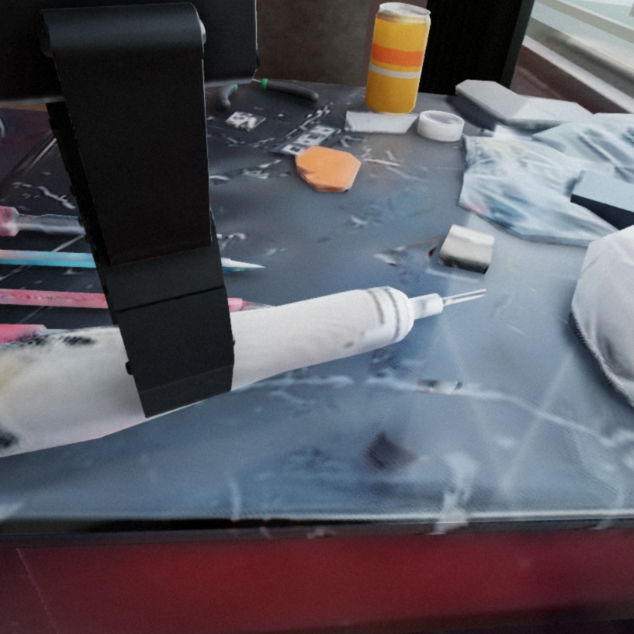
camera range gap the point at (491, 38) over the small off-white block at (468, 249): 0.552 m
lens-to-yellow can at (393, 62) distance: 0.530 m
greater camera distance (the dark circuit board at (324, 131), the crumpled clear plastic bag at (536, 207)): The dark circuit board
